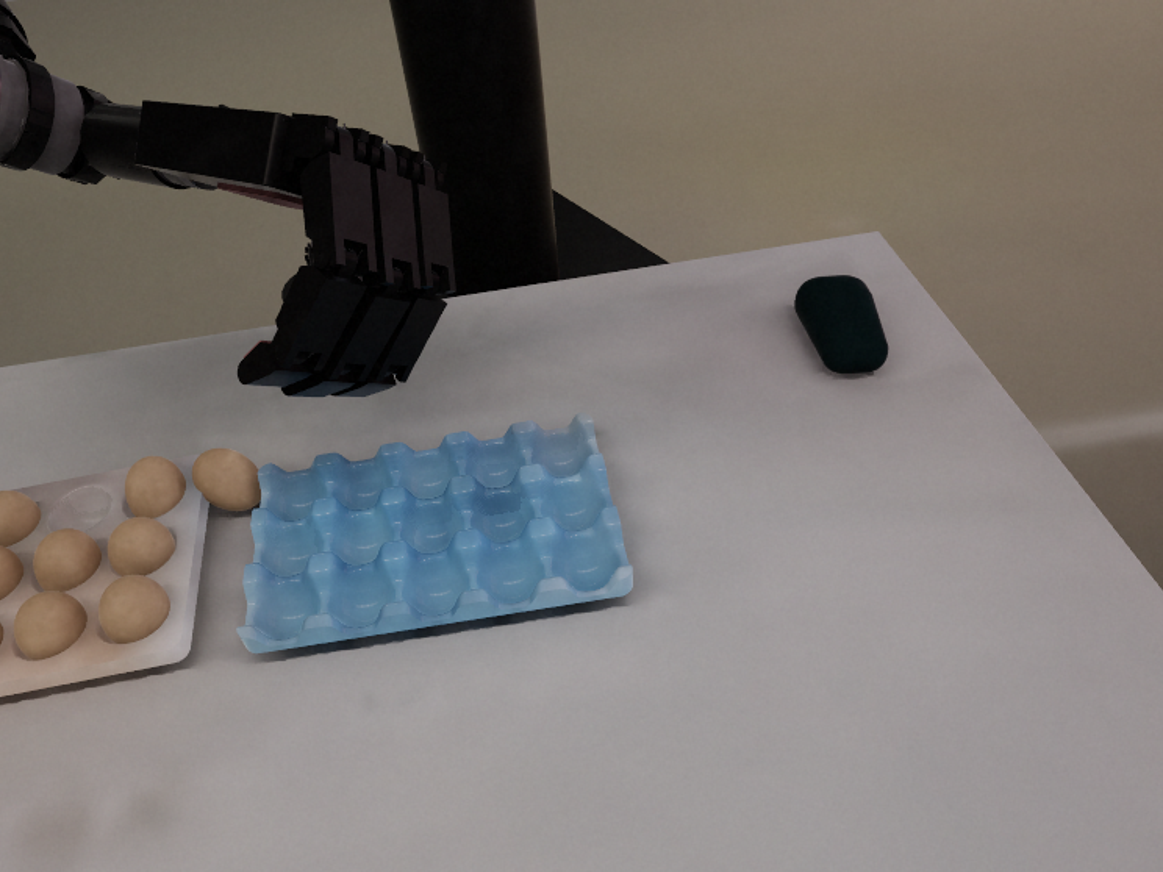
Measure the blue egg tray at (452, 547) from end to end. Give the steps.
Actual span: about 24.0 cm
Endpoints: (253, 559), (612, 502)
Apparent span = sqrt((612 - 253)^2 + (559 - 502)^2) = 363 px
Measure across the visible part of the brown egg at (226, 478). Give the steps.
Actual span: about 4.3 cm
Endpoints: (226, 448), (226, 509)
Apparent span = 509 - 448 = 61 px
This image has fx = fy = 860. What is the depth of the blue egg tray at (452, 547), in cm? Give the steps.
Depth = focal length * actual span / apparent span = 860 * 24.0 / 363 = 56.9 cm
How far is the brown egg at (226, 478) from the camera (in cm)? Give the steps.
Depth = focal length * actual span / apparent span = 860 * 4.3 / 61 = 60.6 cm
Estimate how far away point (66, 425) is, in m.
0.726
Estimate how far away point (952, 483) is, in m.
0.563
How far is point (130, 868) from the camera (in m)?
0.455
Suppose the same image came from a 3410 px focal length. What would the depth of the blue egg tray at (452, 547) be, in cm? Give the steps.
Depth = focal length * actual span / apparent span = 3410 * 24.0 / 363 = 225.5 cm
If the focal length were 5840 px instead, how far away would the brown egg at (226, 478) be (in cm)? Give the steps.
Depth = focal length * actual span / apparent span = 5840 * 4.3 / 61 = 411.7 cm
